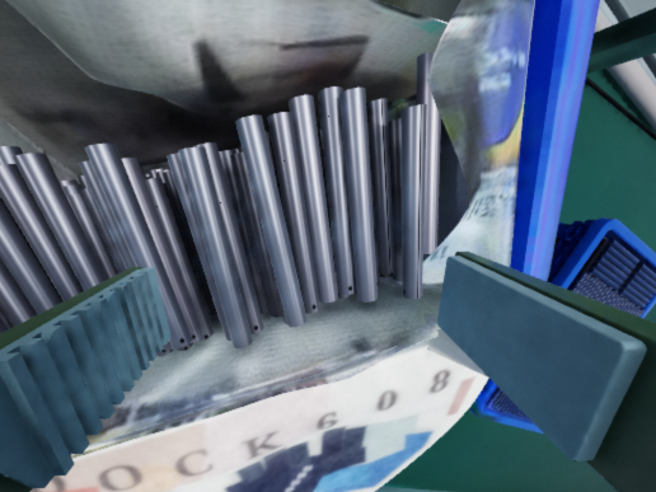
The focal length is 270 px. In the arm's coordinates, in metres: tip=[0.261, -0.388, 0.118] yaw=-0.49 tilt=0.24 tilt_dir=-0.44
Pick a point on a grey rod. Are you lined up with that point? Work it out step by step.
Grey rod: pixel (350, 109)
Spot straight below the gripper: (252, 229)
Offset right in the image ≈ 0.061 m
Offset up in the image ≈ 0.072 m
Image right, in the arm's axes = (cos(yaw), sin(yaw)) = (cos(-0.49), sin(-0.49)) = (0.882, -0.471)
Image up, in the arm's axes = (-sin(yaw), cos(yaw)) = (0.471, 0.882)
Move = offset right · image right + offset up · image up = 0.061 · (0.882, -0.471) + 0.072 · (0.471, 0.882) = (0.088, 0.035) m
Goal = tip + move = (0.261, -0.388) + (0.088, 0.035) = (0.349, -0.353) m
Length of the move = √(0.088² + 0.035²) = 0.095 m
Lined up (within 0.02 m)? 0.095 ≥ 0.02, so no
